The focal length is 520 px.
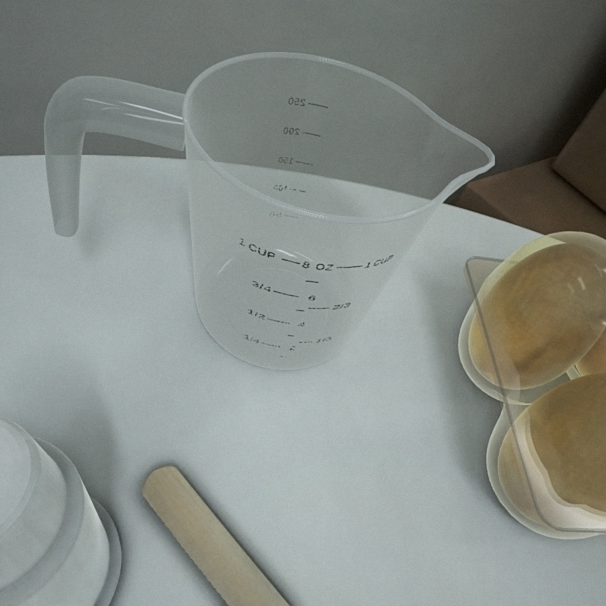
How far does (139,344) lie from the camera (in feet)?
0.630

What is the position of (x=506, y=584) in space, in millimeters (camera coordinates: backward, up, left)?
(-165, -90, -65)

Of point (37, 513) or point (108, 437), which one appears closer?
point (37, 513)

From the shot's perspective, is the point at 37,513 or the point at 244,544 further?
the point at 244,544

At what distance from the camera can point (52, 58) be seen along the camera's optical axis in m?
0.380

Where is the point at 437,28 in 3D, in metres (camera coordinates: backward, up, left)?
(-0.526, 0.279, -0.137)

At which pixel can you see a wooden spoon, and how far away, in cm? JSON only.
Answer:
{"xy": [197, 535], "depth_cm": 15.1}

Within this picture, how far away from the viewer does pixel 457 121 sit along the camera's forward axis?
0.657m

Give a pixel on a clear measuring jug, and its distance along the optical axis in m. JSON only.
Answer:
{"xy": [280, 279], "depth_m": 0.146}

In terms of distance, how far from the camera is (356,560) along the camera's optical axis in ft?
0.527

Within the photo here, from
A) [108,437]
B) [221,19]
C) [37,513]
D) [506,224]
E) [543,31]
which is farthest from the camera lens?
[543,31]

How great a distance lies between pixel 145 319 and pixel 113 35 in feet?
0.953

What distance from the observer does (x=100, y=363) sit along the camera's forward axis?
184 mm

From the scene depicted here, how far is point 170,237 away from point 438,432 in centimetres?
13.9

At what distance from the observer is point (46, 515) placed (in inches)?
3.75

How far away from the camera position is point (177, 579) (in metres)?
0.148

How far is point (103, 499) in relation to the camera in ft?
0.514

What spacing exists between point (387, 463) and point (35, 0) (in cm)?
37.2

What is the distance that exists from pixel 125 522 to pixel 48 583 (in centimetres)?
5.5
